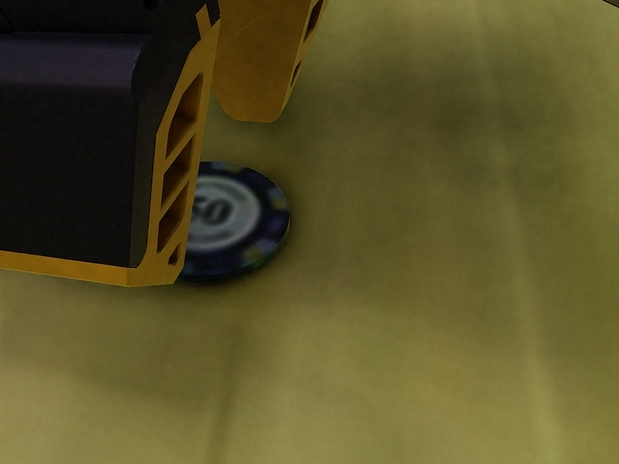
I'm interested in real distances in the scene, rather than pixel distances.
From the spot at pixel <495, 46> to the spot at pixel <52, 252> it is 17.7 cm.
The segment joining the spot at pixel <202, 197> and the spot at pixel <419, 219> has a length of 5.3 cm.
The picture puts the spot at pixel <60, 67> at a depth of 8.7 cm.
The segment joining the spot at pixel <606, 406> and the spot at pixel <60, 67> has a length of 11.5 cm.
